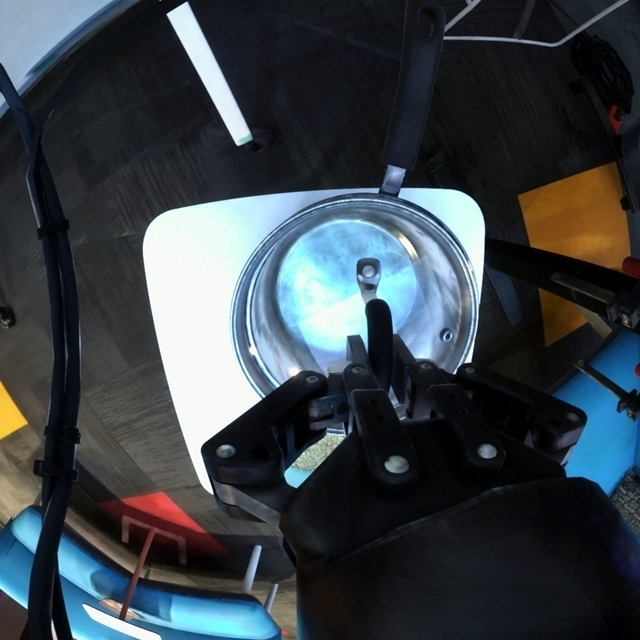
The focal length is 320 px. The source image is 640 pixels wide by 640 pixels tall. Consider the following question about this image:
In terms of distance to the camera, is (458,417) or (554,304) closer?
(458,417)

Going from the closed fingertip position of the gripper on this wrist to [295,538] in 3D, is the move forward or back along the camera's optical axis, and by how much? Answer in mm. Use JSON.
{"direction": "back", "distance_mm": 113}

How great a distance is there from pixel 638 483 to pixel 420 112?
1.492 m

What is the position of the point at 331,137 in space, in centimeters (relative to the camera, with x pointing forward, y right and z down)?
(80.5, 3.3, -51.5)

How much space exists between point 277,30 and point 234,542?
87.51 inches

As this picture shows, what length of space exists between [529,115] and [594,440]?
1.055m

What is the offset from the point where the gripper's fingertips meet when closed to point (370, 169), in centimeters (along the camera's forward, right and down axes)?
(66.5, 11.7, -44.8)

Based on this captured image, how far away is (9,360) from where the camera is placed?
3.337 feet

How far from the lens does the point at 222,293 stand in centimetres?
31.0

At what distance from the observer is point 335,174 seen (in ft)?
2.762

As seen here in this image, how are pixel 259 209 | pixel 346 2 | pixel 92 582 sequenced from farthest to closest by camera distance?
pixel 92 582 → pixel 346 2 → pixel 259 209

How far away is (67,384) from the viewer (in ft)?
0.247

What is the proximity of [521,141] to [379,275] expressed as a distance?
1.050m

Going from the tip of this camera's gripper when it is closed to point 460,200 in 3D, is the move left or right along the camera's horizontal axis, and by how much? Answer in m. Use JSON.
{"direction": "right", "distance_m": 0.113}

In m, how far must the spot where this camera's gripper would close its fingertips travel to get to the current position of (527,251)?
0.675

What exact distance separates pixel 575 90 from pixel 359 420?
1414mm

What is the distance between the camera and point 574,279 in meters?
0.355

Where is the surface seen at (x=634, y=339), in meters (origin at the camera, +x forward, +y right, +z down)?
(0.581, 0.874, 0.055)

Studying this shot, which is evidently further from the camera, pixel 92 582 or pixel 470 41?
pixel 92 582

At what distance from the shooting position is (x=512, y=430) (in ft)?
0.360

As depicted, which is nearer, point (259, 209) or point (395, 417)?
point (395, 417)

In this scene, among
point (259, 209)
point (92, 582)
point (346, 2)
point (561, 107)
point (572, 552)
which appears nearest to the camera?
point (572, 552)

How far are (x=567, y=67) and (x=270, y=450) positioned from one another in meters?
1.492

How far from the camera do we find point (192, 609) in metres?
0.996

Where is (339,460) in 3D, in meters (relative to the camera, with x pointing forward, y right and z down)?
(0.081, 0.005, 0.038)

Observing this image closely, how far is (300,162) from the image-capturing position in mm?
827

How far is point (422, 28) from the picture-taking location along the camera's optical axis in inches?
26.40
